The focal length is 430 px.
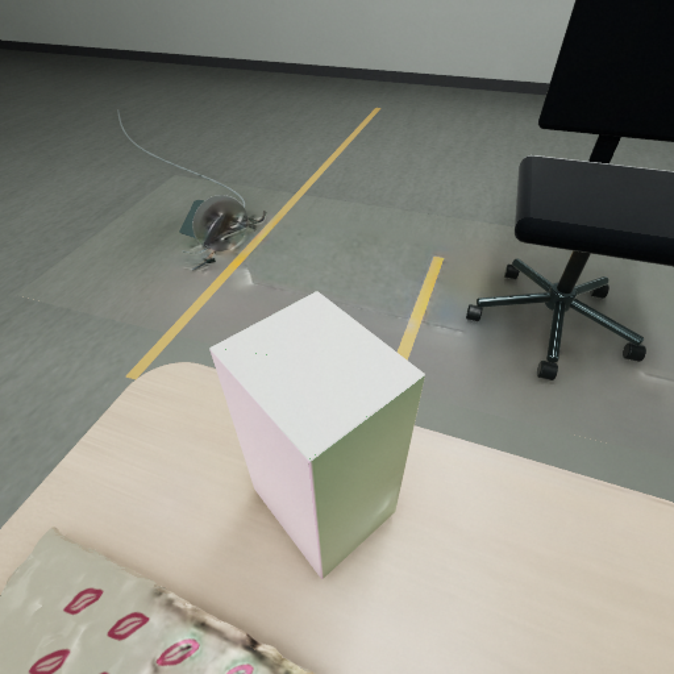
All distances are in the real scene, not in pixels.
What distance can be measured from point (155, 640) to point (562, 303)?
1459 millimetres

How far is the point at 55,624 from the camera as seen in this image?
10.96 inches

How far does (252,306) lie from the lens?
161.0 centimetres

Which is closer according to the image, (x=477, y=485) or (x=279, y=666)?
(x=279, y=666)

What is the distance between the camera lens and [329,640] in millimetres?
297

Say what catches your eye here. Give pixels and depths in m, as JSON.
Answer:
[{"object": "office chair", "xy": [585, 90], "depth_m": 1.226}]

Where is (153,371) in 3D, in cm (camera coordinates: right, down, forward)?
(-20.2, 3.8, 47.0)

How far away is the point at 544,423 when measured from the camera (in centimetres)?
123.8

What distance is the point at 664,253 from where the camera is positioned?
1.029 m

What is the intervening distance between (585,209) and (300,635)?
1197 mm

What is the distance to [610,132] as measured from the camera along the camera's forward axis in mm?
1277

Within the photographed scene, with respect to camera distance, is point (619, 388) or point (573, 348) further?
point (573, 348)

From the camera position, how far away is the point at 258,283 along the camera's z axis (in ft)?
5.593

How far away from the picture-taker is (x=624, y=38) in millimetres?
1126

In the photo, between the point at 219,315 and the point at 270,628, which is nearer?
the point at 270,628

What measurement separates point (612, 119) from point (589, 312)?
22.74 inches

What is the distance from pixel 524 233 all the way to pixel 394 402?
1037mm

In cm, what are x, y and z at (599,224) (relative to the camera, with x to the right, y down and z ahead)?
(65.8, -28.2, 107.3)
